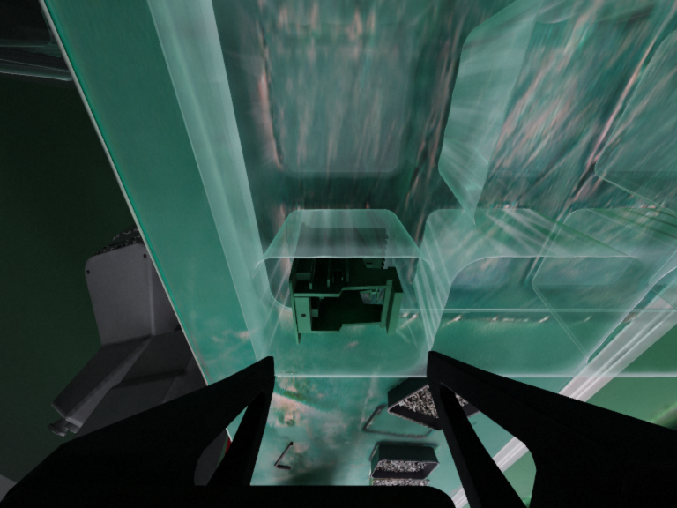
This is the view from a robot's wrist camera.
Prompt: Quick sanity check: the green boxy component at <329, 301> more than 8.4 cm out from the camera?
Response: Yes.

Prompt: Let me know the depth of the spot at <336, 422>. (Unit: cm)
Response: Roughly 34 cm.

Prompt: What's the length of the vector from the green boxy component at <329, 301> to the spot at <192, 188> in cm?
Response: Roughly 11 cm.

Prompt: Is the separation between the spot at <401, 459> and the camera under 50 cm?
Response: Yes.

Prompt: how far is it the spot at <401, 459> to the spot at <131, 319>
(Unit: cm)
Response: Roughly 70 cm.

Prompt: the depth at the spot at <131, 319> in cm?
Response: Roughly 66 cm.

